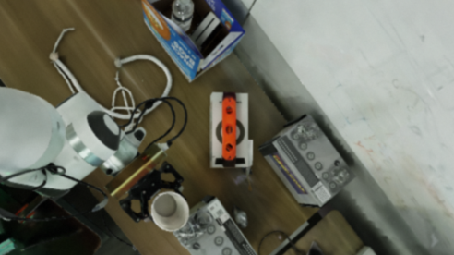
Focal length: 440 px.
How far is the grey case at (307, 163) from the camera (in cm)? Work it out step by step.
Actual span ~ 24.3 cm
Endpoints: (282, 130), (332, 196)
Span in the image = sqrt((332 - 282)**2 + (196 - 130)**2) = 83 px
Distance = focal length * actual span / span in the image = 440 * 24.3 / 83 = 128.8 cm
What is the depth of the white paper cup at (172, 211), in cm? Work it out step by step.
Actual span ~ 9.1 cm
Endpoints: (151, 211), (189, 211)
Span in the image = 189 - 151 = 38 px
Distance = focal length * actual span / span in the image = 440 * 9.1 / 38 = 105.4 cm
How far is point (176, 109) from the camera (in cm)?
138.8
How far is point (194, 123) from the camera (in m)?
1.396
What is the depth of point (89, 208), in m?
1.840
